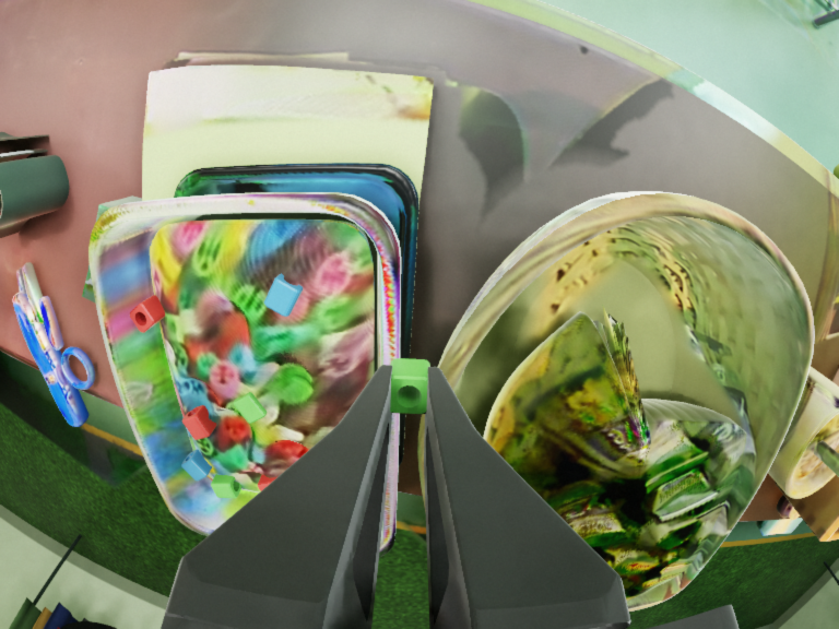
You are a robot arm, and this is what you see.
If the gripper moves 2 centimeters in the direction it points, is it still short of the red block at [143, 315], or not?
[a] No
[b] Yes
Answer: [b] Yes
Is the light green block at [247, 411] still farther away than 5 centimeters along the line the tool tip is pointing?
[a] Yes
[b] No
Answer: [b] No
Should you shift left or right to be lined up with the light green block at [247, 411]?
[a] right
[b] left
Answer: [b] left
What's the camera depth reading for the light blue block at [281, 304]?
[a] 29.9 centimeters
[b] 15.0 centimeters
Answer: [b] 15.0 centimeters
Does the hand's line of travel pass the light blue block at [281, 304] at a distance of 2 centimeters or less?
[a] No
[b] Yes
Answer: [a] No
